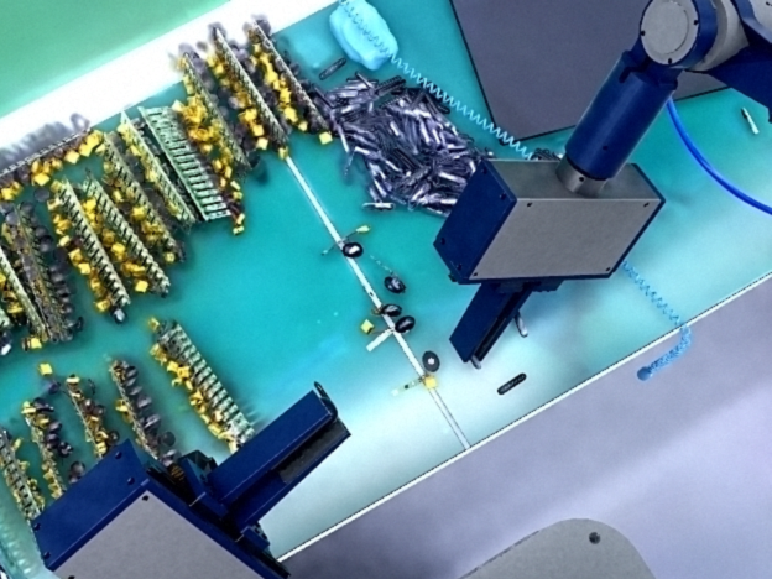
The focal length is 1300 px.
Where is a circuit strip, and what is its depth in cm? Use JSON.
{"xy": [104, 265], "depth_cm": 106.6}
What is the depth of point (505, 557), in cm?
139.7
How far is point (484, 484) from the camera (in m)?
1.79
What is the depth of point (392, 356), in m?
1.08
